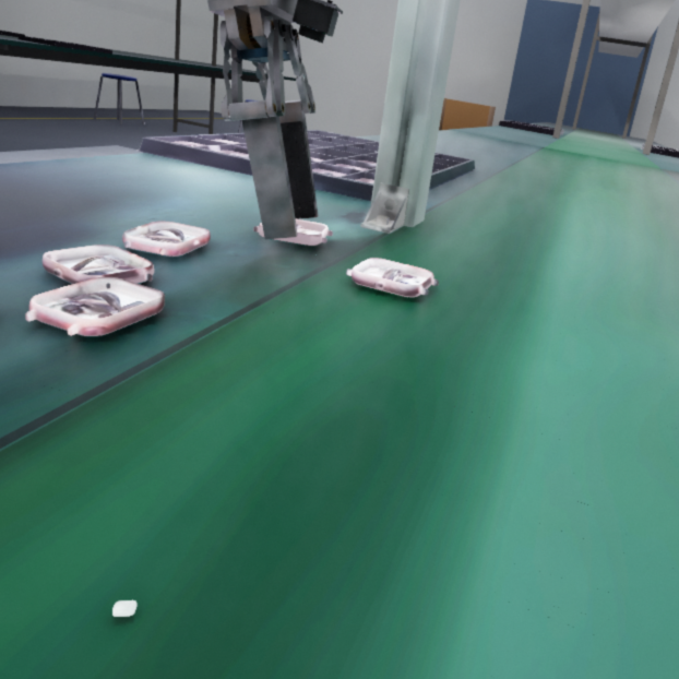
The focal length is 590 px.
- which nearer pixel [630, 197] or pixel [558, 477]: pixel [558, 477]
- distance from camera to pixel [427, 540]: 17.0 cm
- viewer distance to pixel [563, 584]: 15.8 cm
